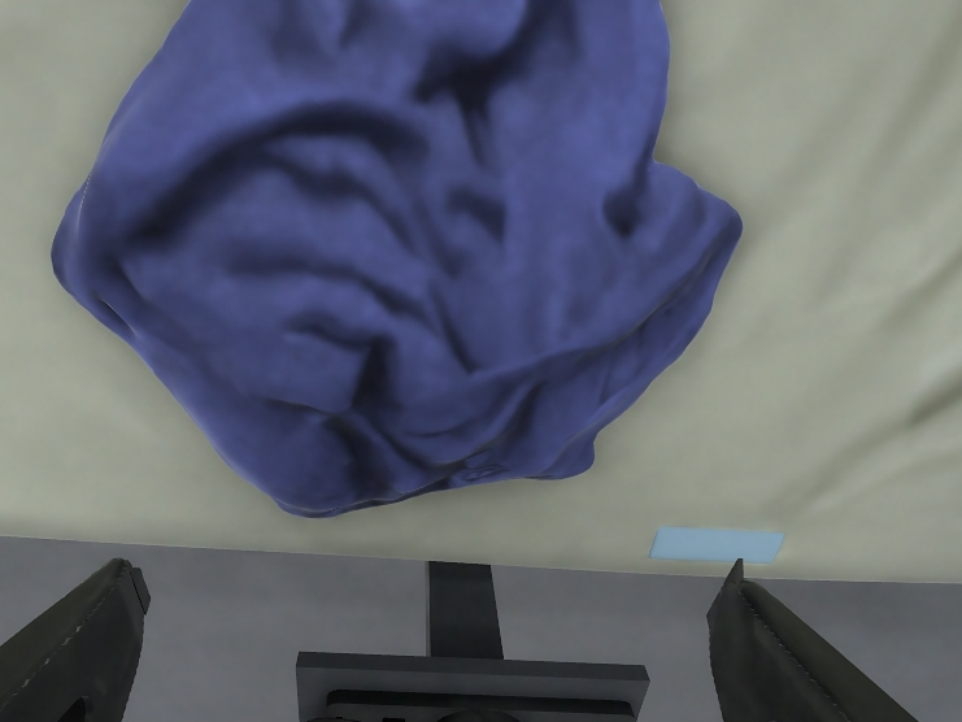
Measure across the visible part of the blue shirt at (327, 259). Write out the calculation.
Real span ≈ 26.6 cm
Endpoints: (50, 259), (729, 259)
Span in the image = 729 − 50 = 679 px
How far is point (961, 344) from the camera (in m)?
0.295
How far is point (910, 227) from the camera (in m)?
0.268
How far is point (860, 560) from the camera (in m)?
0.362
